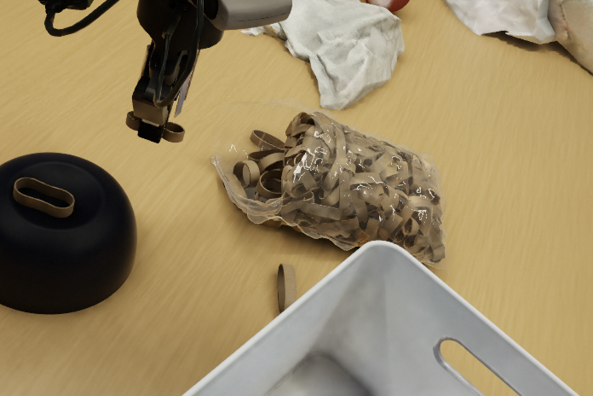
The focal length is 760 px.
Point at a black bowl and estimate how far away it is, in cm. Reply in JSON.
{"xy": [21, 278], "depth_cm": 66.0}
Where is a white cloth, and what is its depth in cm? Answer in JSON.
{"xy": [364, 49], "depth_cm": 107.8}
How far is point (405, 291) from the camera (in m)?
0.654
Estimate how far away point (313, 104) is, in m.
1.035
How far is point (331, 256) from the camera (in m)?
0.840
